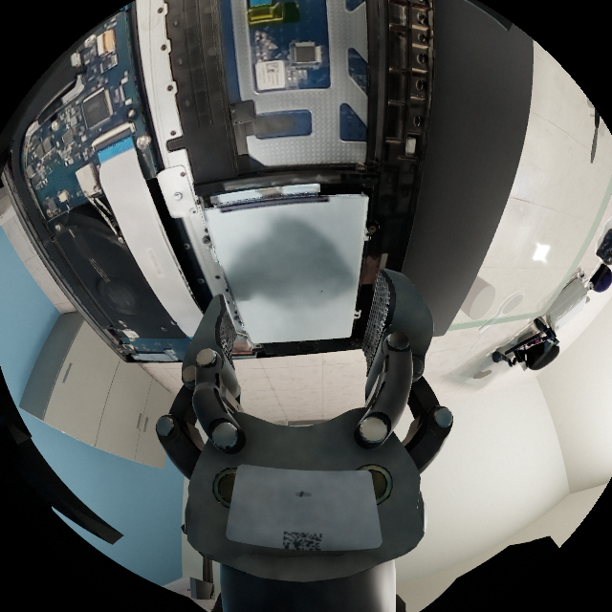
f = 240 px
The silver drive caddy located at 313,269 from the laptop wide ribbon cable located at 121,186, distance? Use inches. 4.1
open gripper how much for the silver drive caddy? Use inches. 2.9
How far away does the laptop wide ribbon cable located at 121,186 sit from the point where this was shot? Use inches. 3.0
